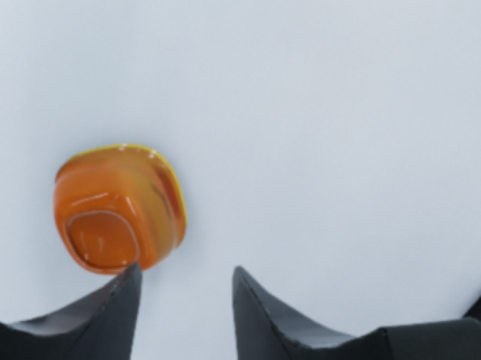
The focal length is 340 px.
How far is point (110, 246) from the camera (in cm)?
21.7
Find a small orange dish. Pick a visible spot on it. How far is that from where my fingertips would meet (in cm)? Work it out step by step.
Where the fingertips would meet: at (186, 261), depth ≈ 14.4 cm
Small orange dish: at (126, 190), depth ≈ 19.9 cm
Forward = object depth - fingertip depth = 19.9 - 14.4 = 5.5 cm
Right of the fingertips ≈ -3.7 cm
Down from the fingertips ≈ -3.8 cm
Straight-line distance = √(forward² + right² + down²) = √(5.5² + (-3.7)² + (-3.8)²) = 7.6 cm
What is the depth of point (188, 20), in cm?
17.2
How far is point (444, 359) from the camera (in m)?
0.031
